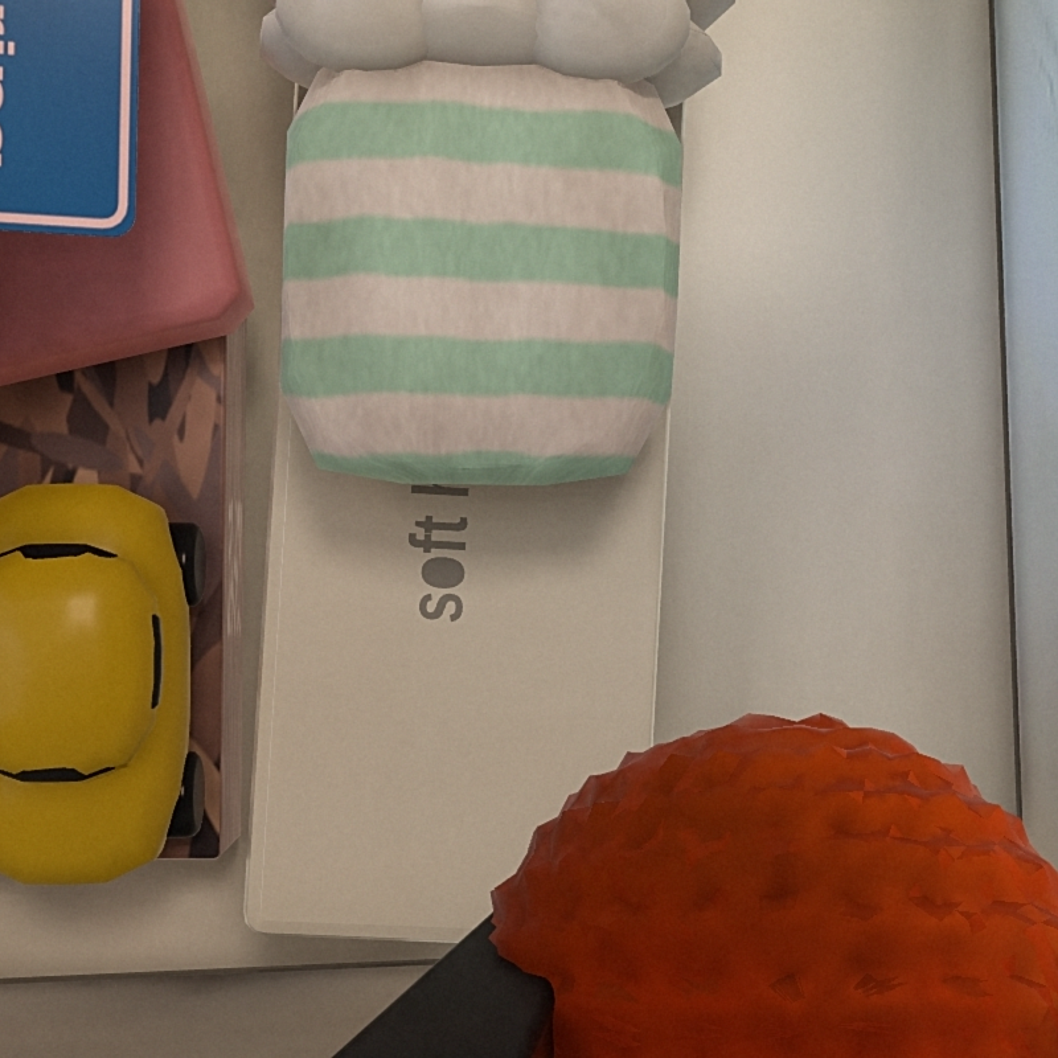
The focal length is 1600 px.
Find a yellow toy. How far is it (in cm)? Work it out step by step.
Position in the image: (61, 679)
Opposite edges: (75, 884), (78, 484)
Span in pixels = sqrt((78 - 75)^2 + (884 - 484)^2) = 400 px
Real span: about 5.3 cm
Distance = focal length * real span / span in pixels = 1600 * 5.3 / 400 = 21.2 cm
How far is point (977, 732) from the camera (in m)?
0.258
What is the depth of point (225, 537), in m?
0.230
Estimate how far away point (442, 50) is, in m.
0.183
